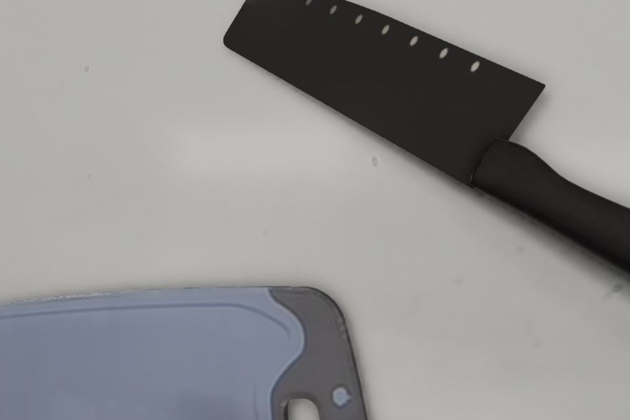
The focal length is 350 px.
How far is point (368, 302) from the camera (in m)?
0.184
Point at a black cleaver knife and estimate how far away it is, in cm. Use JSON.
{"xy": [315, 32], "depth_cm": 19.8}
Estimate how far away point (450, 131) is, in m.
0.171
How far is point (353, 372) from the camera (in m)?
0.178
